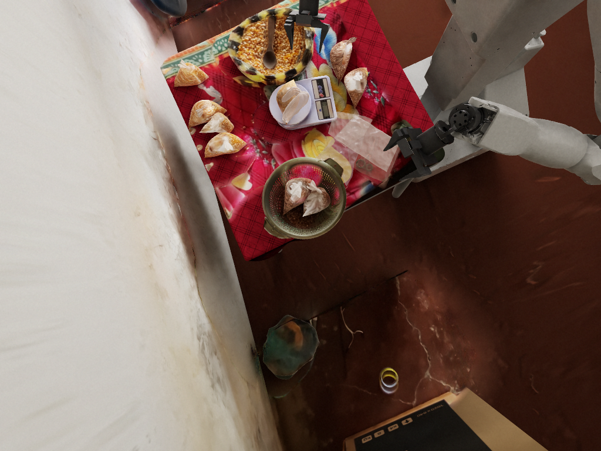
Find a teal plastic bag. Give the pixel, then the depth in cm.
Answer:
(283, 353), 178.4 cm

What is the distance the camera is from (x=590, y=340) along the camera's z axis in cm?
182.1

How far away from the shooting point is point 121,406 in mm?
749

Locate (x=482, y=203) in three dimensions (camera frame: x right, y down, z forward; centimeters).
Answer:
(92.7, -11.2, 192.7)

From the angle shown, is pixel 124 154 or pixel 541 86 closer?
pixel 124 154

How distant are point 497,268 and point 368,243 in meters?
0.65

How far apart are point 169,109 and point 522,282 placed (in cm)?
185.8

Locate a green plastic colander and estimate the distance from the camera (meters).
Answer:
[311, 222], 1.247 meters

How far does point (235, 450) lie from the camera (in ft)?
4.13

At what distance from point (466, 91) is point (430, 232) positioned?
80.2 cm

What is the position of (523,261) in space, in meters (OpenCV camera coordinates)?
(1.111, 0.177, 1.883)

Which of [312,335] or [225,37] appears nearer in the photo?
[225,37]

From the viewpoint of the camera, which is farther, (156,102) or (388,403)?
(388,403)

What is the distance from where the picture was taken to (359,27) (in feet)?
4.37

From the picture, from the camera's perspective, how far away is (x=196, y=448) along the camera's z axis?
3.281 ft

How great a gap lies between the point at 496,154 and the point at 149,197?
1692mm

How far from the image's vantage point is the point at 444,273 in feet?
6.25

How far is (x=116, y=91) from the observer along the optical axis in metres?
1.16

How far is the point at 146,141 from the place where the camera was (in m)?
1.28
